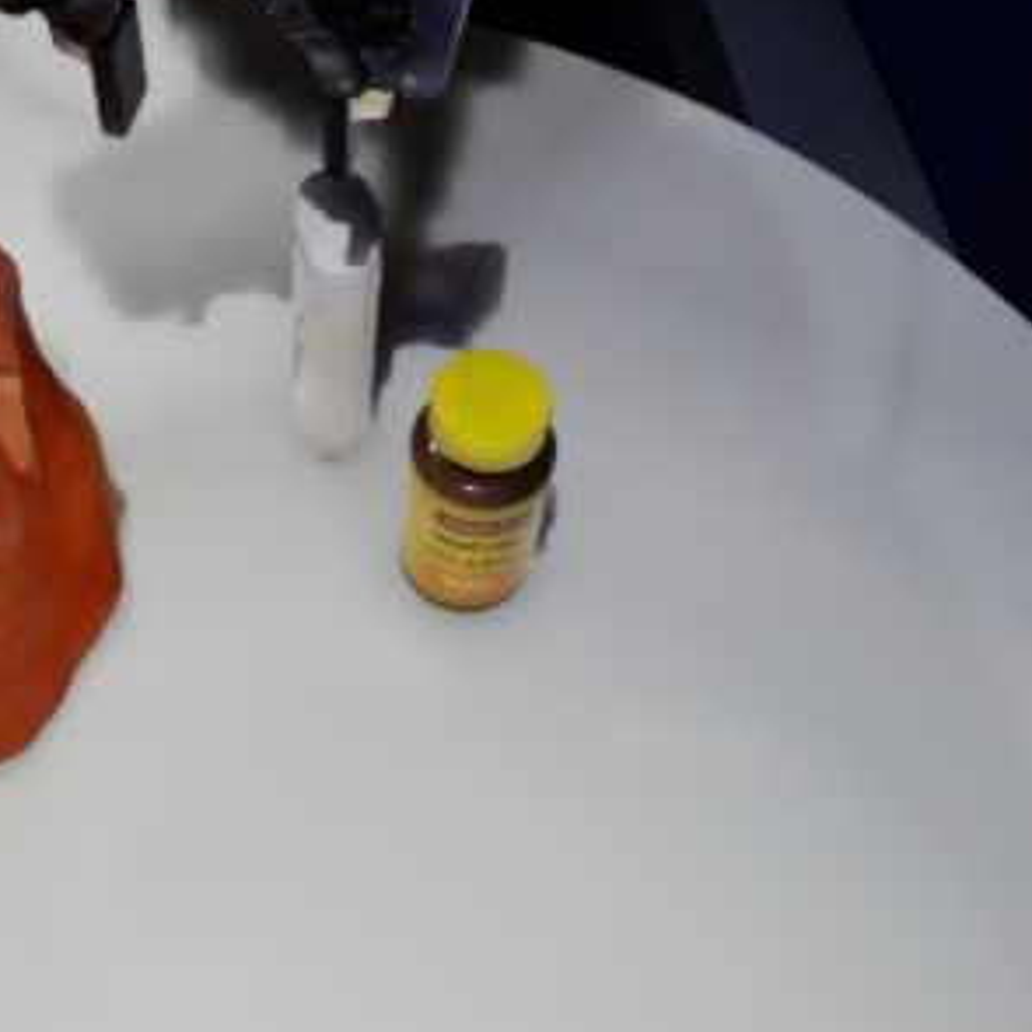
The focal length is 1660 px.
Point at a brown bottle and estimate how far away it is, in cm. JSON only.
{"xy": [463, 561], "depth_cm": 57.9}
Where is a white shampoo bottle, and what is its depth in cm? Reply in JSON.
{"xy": [337, 365], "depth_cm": 59.8}
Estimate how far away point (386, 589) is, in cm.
61.5
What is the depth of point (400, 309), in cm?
69.6
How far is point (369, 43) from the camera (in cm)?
44.4
